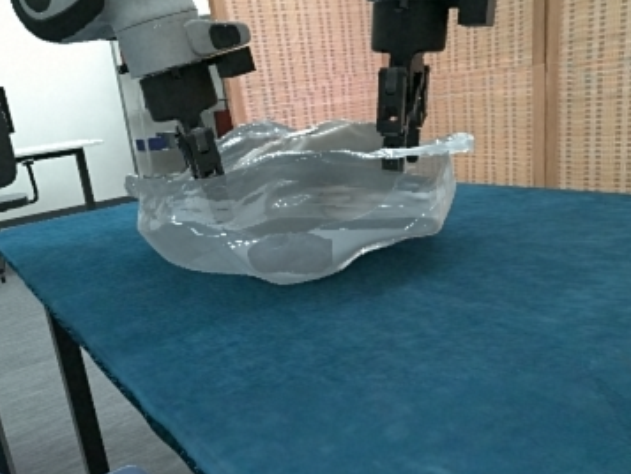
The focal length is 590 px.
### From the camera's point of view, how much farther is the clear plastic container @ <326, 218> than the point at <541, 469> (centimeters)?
Roughly 26.0 cm

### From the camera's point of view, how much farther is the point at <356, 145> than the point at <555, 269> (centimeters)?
Roughly 8.2 cm

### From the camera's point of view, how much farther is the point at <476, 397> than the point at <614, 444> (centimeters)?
Roughly 5.5 cm

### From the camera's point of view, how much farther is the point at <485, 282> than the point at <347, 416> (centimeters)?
Roughly 19.5 cm

